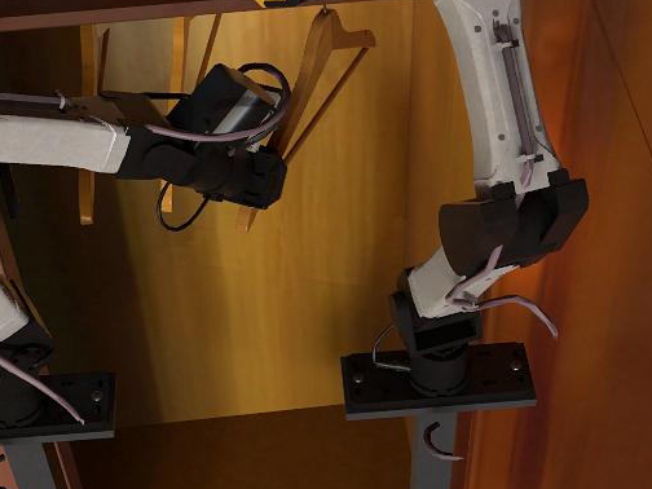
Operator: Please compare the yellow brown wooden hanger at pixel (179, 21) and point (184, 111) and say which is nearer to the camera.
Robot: Point (184, 111)
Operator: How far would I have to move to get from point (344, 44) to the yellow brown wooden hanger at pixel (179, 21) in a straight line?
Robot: 0.7 ft
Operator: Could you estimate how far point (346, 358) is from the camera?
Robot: 4.6 ft
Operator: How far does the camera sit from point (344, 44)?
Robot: 5.0 ft
